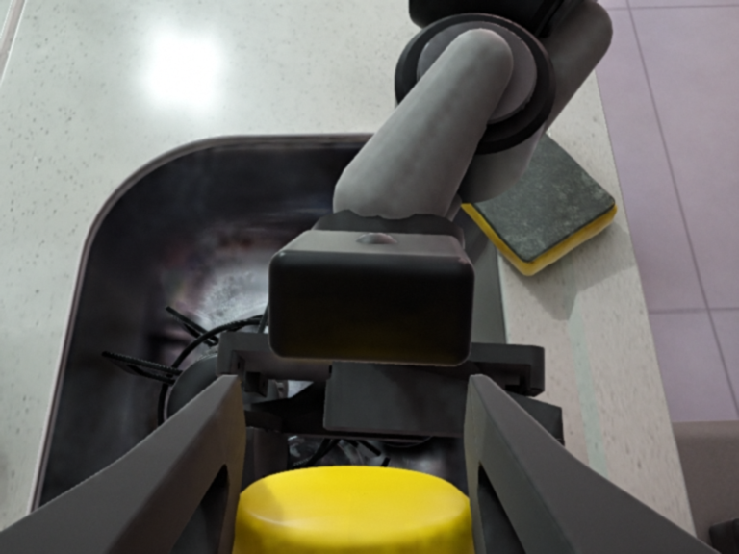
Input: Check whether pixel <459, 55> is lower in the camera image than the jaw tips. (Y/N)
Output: N
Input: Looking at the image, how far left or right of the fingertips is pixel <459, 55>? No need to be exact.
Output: Right 3 cm
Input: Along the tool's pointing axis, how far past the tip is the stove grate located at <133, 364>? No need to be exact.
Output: Roughly 30 cm
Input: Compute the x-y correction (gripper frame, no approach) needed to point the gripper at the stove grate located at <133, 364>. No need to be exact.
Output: Left 17 cm, down 23 cm
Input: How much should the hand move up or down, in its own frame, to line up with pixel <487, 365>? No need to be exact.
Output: Down 5 cm
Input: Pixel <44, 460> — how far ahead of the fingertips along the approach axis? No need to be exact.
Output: Roughly 21 cm
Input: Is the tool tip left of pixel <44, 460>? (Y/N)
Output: N
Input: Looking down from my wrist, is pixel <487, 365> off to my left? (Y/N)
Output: N
